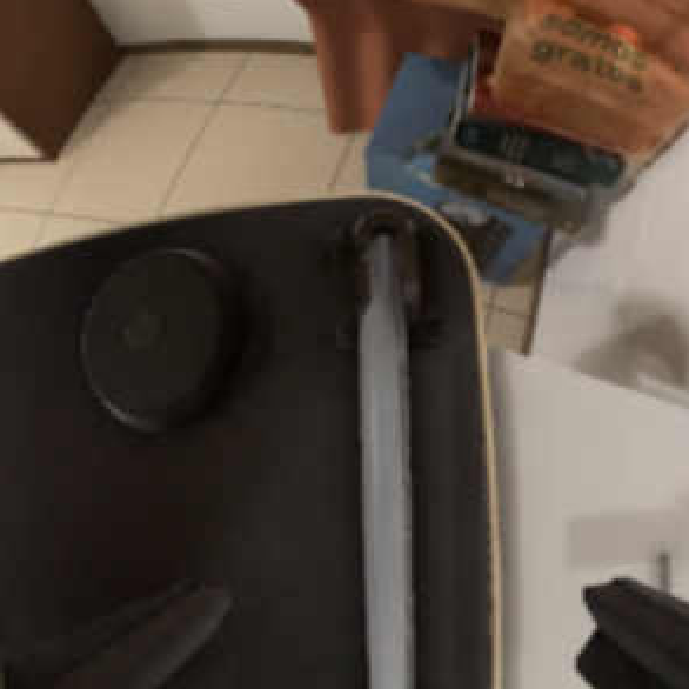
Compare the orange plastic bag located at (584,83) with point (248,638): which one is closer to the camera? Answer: Point (248,638)
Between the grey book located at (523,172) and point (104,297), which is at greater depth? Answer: The grey book located at (523,172)
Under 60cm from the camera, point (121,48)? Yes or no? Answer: No
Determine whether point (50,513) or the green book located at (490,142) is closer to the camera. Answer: Point (50,513)
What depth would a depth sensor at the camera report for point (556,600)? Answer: 15.3cm
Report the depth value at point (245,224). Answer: 19.5cm
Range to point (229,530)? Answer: 16.5cm
